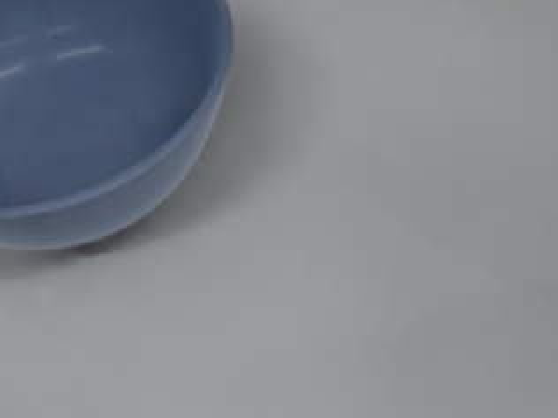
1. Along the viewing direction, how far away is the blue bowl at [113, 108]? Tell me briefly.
31.1 cm or so.
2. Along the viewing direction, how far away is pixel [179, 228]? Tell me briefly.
It's about 28.4 cm away.
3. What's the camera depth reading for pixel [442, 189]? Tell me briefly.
Close to 29.0 cm.
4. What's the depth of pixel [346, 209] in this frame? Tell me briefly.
28.7 cm.
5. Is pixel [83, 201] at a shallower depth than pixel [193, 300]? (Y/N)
Y
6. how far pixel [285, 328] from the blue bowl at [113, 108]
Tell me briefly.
roughly 11.5 cm
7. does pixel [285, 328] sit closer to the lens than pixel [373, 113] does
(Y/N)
Y
